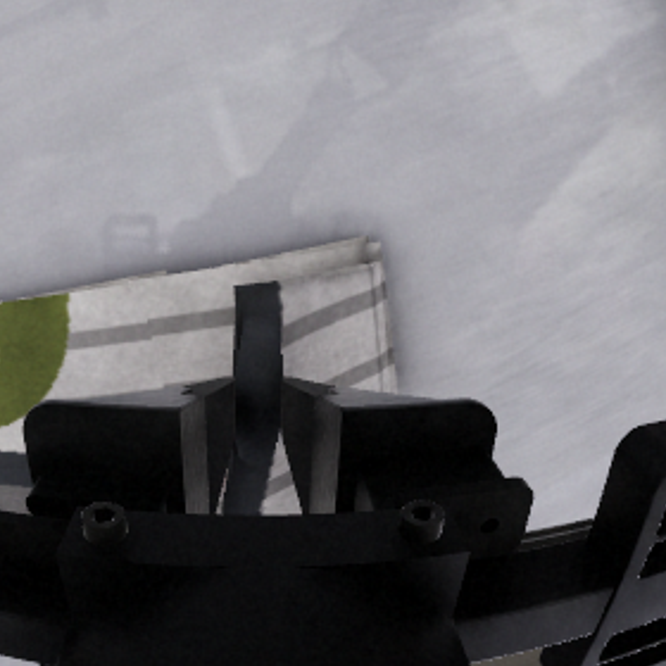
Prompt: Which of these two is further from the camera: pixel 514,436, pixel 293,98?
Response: Pixel 514,436.

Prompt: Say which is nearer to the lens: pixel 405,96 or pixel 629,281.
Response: Pixel 405,96.

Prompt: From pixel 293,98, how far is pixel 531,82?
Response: 4in.

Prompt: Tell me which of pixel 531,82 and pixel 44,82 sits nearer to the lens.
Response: Pixel 44,82.

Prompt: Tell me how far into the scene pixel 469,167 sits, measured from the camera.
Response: 8in.

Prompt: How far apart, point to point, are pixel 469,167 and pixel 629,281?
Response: 4in.

